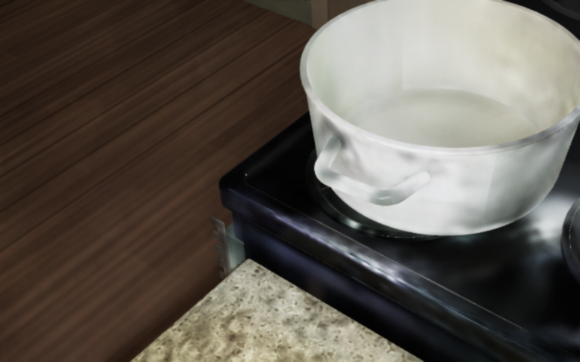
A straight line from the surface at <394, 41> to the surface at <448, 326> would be 29.6 cm long.
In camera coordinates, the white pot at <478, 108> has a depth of 79.5 cm.
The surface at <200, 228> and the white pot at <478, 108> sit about 131.9 cm from each other.
